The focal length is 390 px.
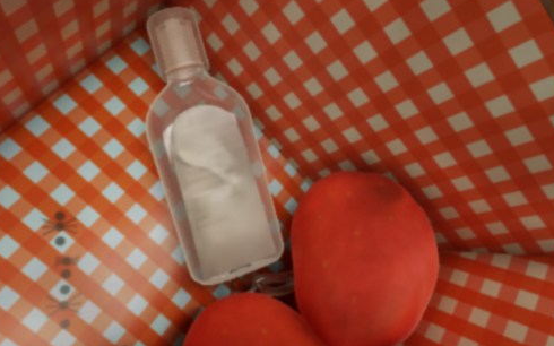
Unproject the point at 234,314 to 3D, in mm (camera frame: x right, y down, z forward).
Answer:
(-12, 40, 107)

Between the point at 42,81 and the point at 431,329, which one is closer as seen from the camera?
the point at 42,81

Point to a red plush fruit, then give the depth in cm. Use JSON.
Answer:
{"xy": [348, 234], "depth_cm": 11.4}

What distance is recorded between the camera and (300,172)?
158 mm

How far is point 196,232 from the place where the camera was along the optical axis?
118 mm

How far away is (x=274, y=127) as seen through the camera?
0.148 metres

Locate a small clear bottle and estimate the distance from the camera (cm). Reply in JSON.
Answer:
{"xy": [207, 136], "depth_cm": 12.3}

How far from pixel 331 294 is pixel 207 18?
9.5 centimetres

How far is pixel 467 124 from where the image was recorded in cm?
11.4

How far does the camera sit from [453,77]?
0.352 feet

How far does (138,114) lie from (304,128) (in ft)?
0.191

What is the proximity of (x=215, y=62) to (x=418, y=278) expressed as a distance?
0.322 ft

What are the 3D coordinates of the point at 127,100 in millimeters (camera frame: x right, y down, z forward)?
(-51, -25, 131)

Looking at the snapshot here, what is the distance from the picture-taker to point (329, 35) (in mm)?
115

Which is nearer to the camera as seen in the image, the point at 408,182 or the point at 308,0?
the point at 308,0

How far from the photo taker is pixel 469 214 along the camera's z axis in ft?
0.442

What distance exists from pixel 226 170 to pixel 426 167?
0.065 m

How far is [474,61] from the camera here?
0.336 ft
